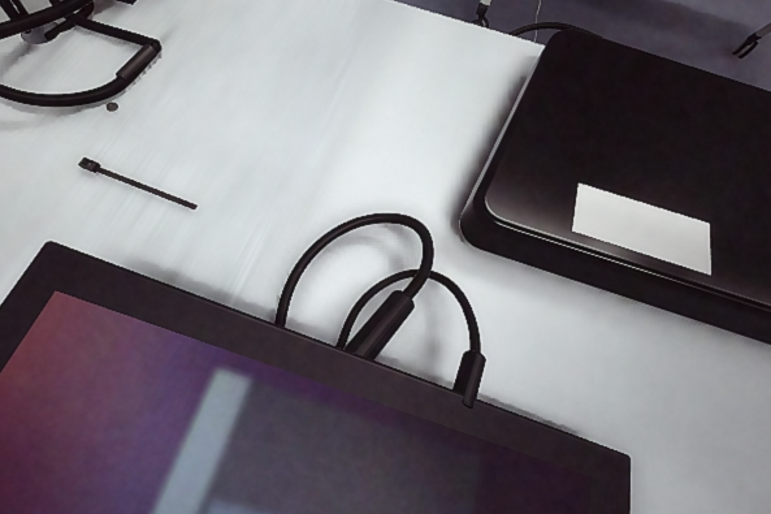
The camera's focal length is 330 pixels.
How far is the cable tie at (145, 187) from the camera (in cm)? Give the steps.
Physical span ≈ 5.7 cm
Opposite edges: (80, 161), (196, 207)
Apparent span = √((196 - 80)² + (207 - 161)²) = 125 px
Depth = focal length × physical span / apparent span = 330 × 5.7 / 125 = 15.0 cm
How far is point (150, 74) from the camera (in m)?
0.166
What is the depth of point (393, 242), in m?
0.142
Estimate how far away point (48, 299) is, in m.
0.072
